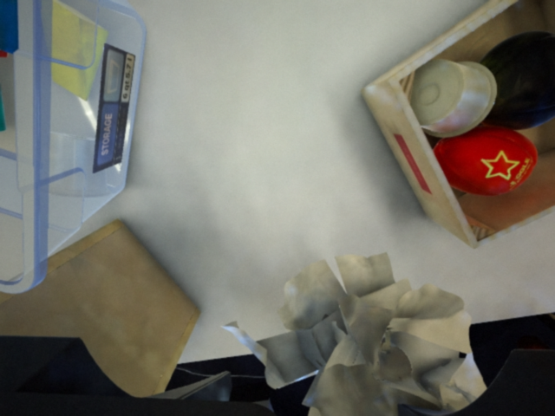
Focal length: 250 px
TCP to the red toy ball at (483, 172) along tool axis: 7.0cm
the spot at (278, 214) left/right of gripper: left
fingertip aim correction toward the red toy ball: right by 12.5cm and up by 10.7cm
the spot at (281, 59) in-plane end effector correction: left by 1.4cm and up by 18.8cm
